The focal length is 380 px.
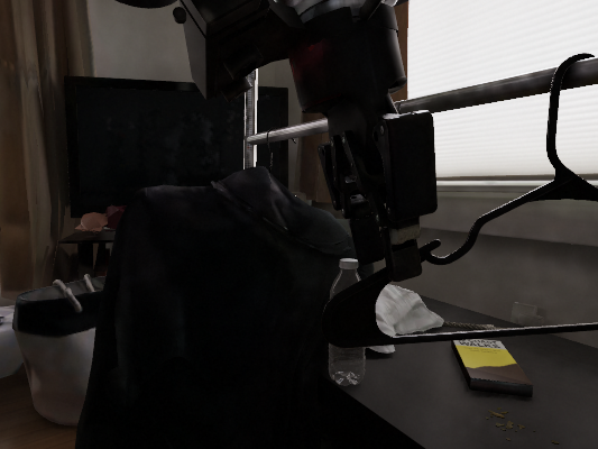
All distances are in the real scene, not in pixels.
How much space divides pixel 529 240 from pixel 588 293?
0.22m

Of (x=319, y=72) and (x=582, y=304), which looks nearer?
(x=319, y=72)

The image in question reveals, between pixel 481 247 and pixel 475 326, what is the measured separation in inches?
22.99

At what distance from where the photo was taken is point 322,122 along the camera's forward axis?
0.55 metres

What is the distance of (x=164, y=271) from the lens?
2.026 feet

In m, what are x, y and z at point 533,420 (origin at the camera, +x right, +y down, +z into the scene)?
(0.324, 0.270, 0.522)

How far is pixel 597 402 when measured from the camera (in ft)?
1.87

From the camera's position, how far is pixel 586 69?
28.7 centimetres

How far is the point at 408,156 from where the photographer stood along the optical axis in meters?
0.20

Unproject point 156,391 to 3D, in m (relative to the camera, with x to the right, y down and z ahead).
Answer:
(-0.239, 0.279, 0.636)

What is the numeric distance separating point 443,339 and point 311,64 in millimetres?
225

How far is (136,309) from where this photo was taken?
62.3 cm

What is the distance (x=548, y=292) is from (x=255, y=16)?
1.34m

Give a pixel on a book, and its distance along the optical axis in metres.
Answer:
(490, 370), 0.621 metres

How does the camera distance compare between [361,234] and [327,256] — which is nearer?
[361,234]

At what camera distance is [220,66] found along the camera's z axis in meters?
0.21

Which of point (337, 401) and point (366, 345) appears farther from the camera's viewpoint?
point (337, 401)

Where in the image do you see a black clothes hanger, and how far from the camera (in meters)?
[348, 322], 0.281 meters

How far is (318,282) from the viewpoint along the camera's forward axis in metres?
0.66
